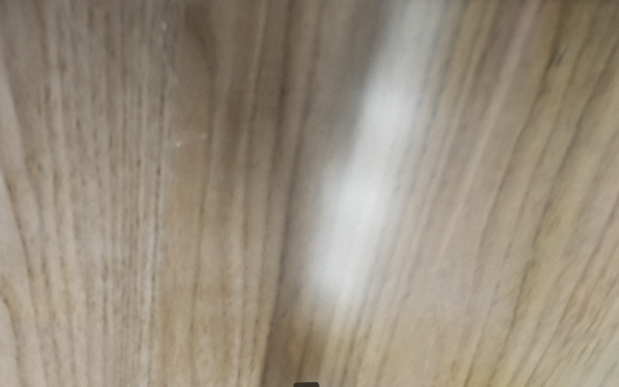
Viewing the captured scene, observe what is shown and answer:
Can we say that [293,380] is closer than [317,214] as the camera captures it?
No

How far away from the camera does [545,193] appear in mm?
137

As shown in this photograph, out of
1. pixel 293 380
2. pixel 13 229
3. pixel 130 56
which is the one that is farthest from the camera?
pixel 293 380

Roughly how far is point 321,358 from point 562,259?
9.4 cm

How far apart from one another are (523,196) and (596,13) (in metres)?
0.06

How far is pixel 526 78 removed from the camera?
12.3 centimetres

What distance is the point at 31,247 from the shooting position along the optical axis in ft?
0.48

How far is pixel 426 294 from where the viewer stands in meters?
0.15

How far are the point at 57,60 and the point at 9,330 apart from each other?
105mm

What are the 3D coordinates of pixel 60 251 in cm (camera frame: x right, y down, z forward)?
(-8.5, 2.0, 14.7)

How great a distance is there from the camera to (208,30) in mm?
119

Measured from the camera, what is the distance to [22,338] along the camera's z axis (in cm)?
16.3

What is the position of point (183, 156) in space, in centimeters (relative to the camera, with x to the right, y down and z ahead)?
(-3.9, -1.1, 13.3)

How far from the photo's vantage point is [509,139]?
131 mm

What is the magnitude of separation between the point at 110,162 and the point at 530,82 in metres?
0.13

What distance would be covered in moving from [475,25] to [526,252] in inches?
3.05

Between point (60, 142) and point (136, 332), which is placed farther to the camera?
point (136, 332)

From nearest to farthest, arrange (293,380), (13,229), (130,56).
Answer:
(130,56)
(13,229)
(293,380)

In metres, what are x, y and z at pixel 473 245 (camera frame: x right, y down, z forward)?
(0.055, 0.018, 0.145)

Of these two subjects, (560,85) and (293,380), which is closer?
(560,85)

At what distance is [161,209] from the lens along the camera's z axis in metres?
0.14

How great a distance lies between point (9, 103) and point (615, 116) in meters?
0.18

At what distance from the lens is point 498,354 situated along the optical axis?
6.46 inches
